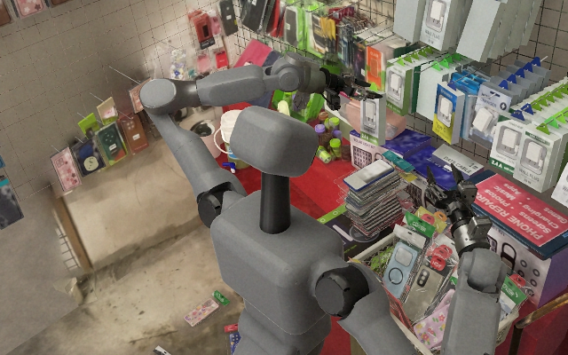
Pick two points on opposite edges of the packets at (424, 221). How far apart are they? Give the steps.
Actual span ≈ 11.6 cm
Edge pixels: (412, 212), (442, 235)
Span in the image = √((442 − 412)² + (235 − 212)²) = 38 px
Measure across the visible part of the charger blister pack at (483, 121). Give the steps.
Actual span ≈ 16.0 cm
Edge pixels: (474, 142), (497, 91)
Span in the image = √((497 − 474)² + (142 − 91)²) = 56 px
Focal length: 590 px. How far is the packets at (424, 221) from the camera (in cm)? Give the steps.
Depth = focal length × actual span ÷ span in the image = 590 × 11.6 ÷ 38 = 180.1 cm
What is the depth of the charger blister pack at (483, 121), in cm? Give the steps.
Depth = focal length × actual span ÷ span in the image = 590 × 16.0 ÷ 56 = 168.6 cm
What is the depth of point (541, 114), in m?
1.55
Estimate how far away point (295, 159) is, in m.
1.21
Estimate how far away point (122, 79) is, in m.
2.53
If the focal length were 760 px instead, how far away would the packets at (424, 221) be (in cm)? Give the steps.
Depth = focal length × actual span ÷ span in the image = 760 × 11.6 ÷ 38 = 232.0 cm
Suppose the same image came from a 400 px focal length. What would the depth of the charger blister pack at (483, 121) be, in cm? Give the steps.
Depth = focal length × actual span ÷ span in the image = 400 × 16.0 ÷ 56 = 114.3 cm
